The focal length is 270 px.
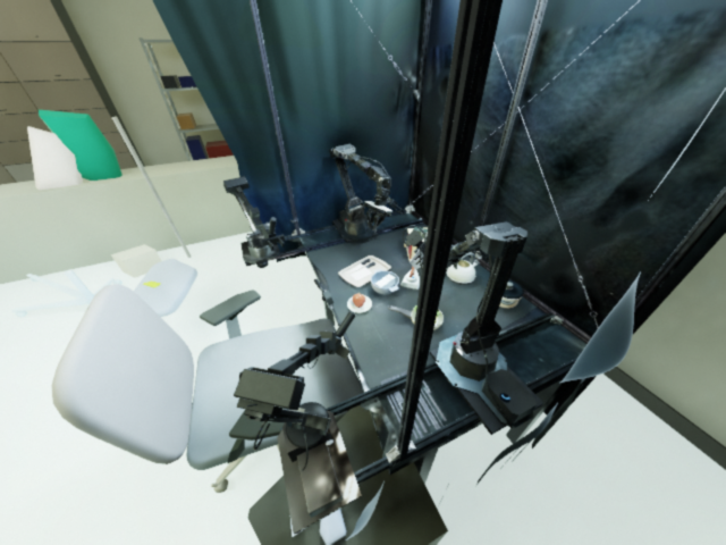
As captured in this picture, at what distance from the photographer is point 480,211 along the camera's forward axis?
1.23 m

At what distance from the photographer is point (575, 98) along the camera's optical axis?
2.560ft

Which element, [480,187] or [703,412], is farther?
[703,412]

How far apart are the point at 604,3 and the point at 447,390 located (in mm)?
1089

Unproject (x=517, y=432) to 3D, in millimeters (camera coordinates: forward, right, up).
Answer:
(1295, 746, -768)

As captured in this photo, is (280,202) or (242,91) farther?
(280,202)

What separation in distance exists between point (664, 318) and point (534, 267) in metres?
0.88

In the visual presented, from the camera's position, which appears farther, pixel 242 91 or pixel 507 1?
pixel 242 91

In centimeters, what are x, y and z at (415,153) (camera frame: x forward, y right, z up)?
(153.0, 30.0, 67.5)

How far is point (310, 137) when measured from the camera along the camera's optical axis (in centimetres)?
129.0

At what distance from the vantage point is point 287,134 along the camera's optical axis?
124.5cm

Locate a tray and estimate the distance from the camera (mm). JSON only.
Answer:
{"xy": [378, 266], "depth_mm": 1291}

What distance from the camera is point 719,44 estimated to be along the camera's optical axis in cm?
53.7

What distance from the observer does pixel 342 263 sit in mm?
1318

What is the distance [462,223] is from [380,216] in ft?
1.43

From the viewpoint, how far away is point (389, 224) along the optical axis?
1.63 m

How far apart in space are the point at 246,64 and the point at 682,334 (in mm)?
2275

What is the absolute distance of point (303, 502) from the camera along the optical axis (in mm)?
581
